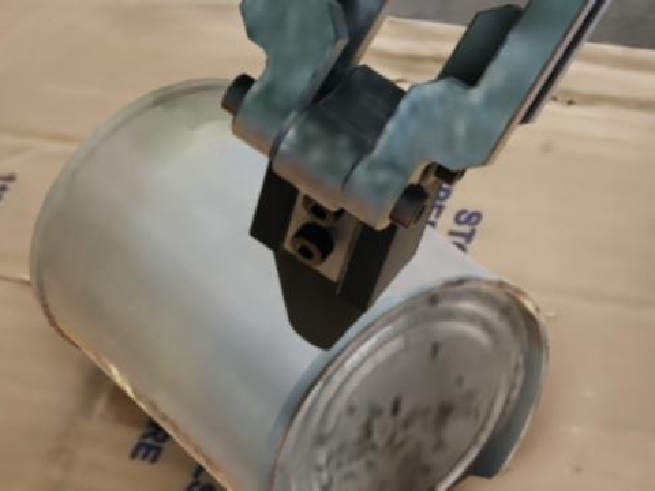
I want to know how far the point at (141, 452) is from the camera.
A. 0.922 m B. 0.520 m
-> B. 0.520 m
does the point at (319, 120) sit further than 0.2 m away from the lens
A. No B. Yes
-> B. Yes
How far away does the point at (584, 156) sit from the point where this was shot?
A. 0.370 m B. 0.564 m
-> B. 0.564 m
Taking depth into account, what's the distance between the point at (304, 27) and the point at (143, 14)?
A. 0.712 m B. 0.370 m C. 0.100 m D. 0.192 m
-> B. 0.370 m
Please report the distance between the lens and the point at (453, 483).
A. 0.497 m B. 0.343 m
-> A. 0.497 m
